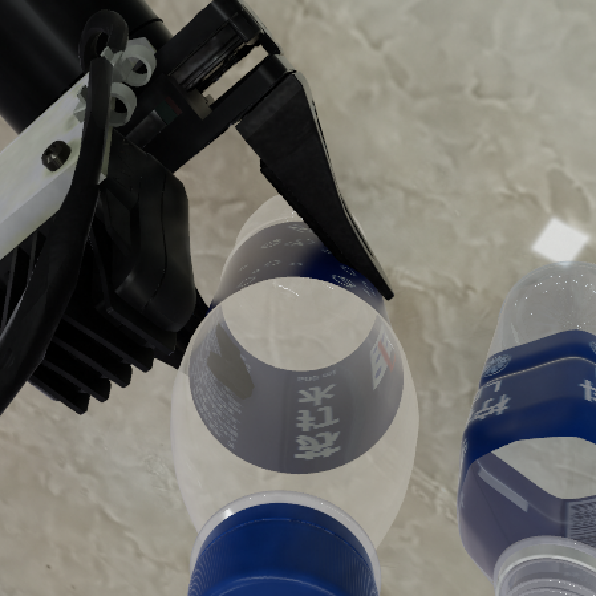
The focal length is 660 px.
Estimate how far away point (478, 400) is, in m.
0.21
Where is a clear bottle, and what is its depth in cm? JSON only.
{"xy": [309, 442], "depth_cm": 12.0}
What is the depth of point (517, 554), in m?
0.16
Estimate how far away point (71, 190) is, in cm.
10.2
